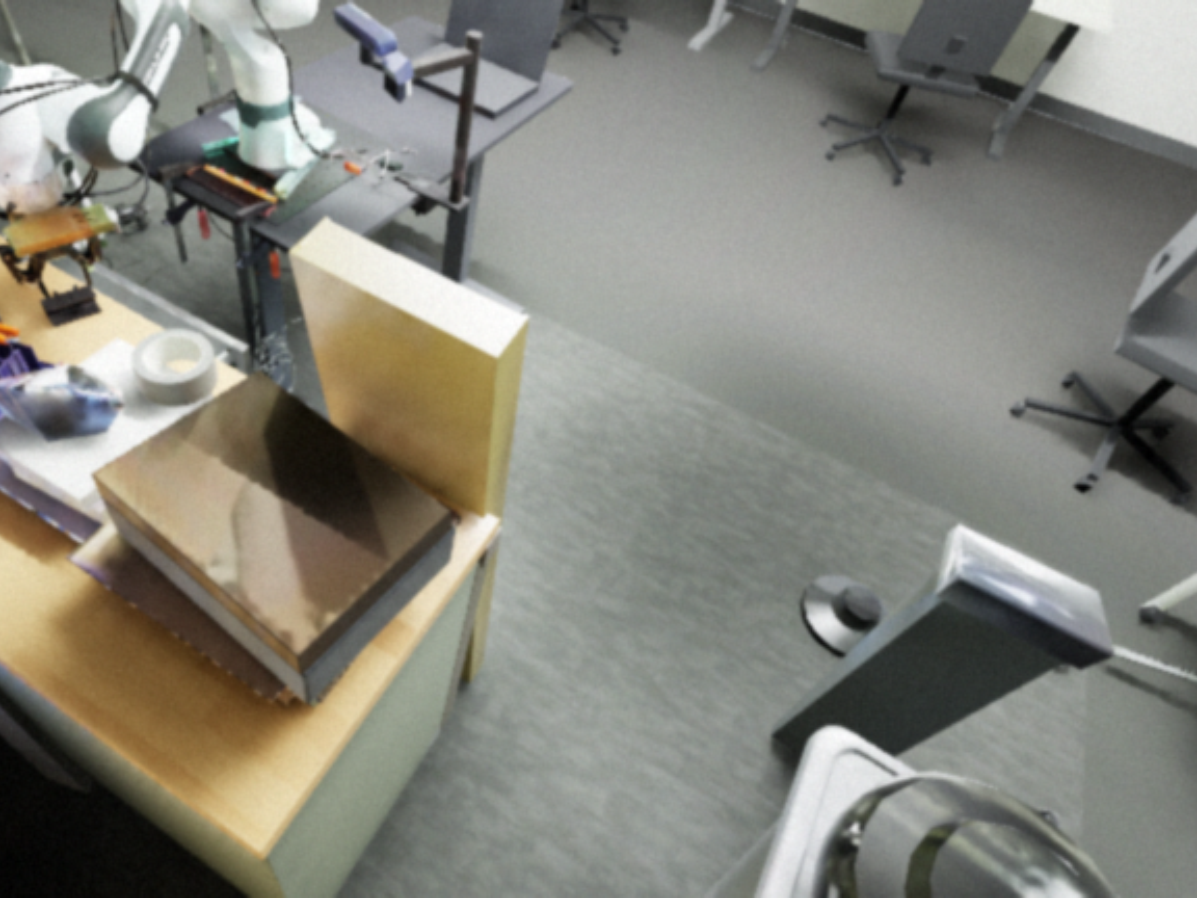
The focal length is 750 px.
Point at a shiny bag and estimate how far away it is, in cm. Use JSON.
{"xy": [59, 406], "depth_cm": 94.5}
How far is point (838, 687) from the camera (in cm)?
165.0
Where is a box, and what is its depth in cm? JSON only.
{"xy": [335, 520], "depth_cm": 83.2}
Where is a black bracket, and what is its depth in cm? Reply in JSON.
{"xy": [77, 302], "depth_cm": 119.8}
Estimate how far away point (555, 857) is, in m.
1.678
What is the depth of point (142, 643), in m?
0.904
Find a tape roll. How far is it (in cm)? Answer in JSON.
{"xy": [150, 346], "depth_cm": 104.3}
